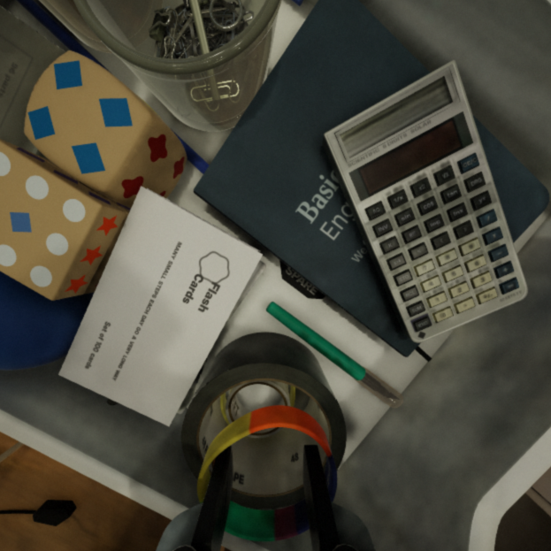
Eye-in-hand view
In this image, the depth of the calculator near column 438, row 248 is roughly five inches.
In this image, the depth of the blue notebook near column 293, row 104 is roughly five inches.
In this image, the depth of the wooden block near column 65, row 100 is roughly four inches.
In this image, the depth of the blue pencil near column 69, row 41 is roughly five inches.
